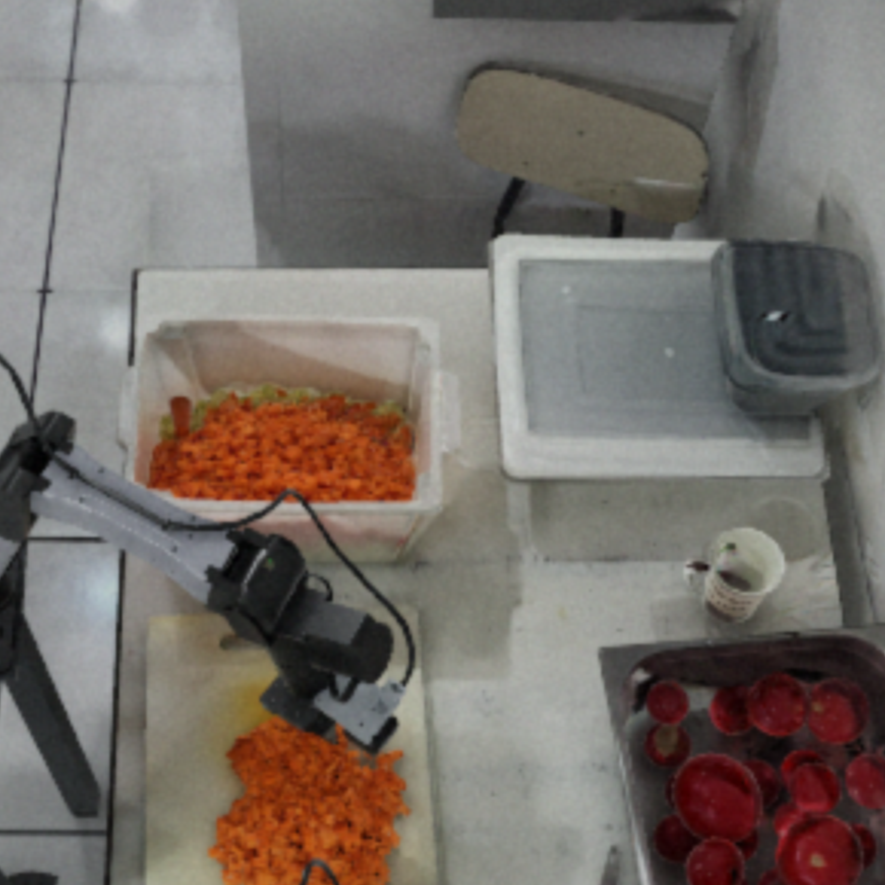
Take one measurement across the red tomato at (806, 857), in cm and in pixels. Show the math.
Physical size ≈ 8.5 cm
Edges: (775, 857), (862, 857)
Size in pixels = 862 - 775 = 87 px
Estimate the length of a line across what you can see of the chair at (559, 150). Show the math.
Physical size ≈ 36.6 cm
Edges: (464, 153), (707, 147)
Size in pixels = sqrt((707 - 464)^2 + (153 - 147)^2) = 243 px
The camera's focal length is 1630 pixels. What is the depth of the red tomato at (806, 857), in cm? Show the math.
Depth = focal length * physical size / size in pixels = 1630 * 8.5 / 87 = 159.3 cm
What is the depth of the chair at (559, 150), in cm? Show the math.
Depth = focal length * physical size / size in pixels = 1630 * 36.6 / 243 = 245.5 cm
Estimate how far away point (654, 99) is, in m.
2.393
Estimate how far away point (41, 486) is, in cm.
142.9
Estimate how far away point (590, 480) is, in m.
1.865
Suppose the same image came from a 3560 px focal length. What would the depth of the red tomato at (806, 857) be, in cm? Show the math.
Depth = focal length * physical size / size in pixels = 3560 * 8.5 / 87 = 347.8 cm
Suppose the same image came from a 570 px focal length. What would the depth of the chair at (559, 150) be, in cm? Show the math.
Depth = focal length * physical size / size in pixels = 570 * 36.6 / 243 = 85.9 cm
